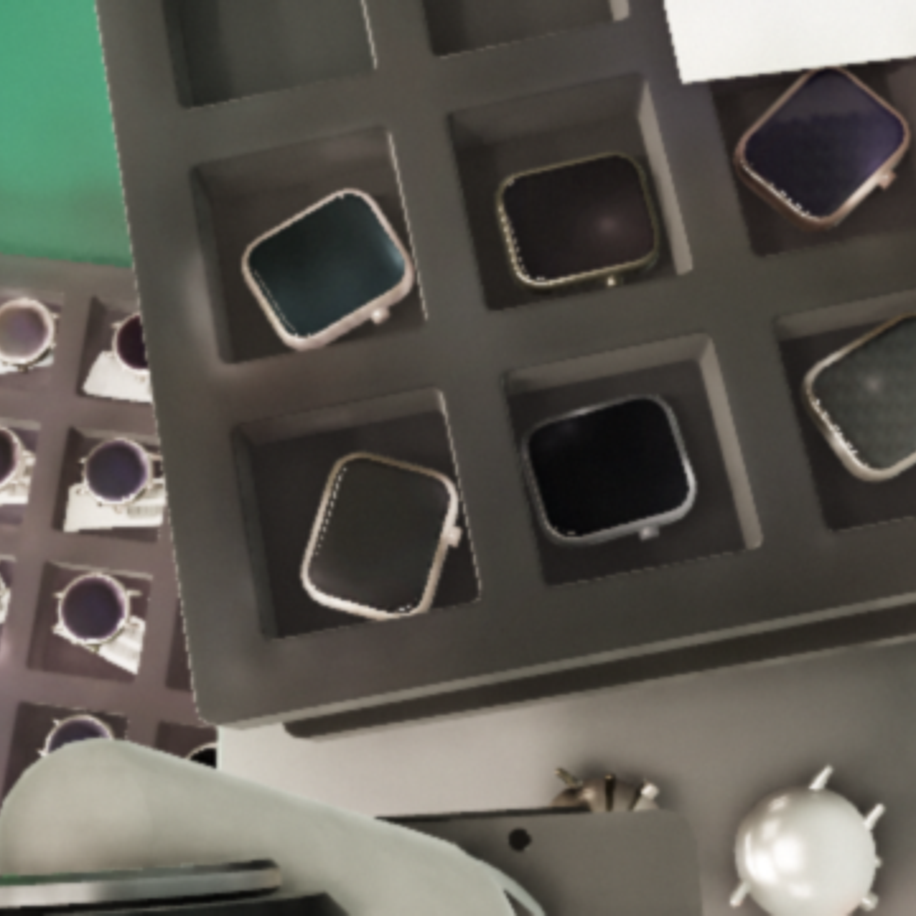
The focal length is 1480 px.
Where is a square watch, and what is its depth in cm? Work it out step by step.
Pixel: (367, 494)
Edge pixels: (361, 615), (407, 463)
Size in the image = √((407 − 361)² + (615 − 463)²) = 159 px
Real size ≈ 4.4 cm
Depth = focal length × real size / size in the image = 1480 × 4.4 / 159 = 41.0 cm
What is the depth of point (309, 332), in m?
0.422
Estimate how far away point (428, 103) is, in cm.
41.8
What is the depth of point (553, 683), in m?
0.418
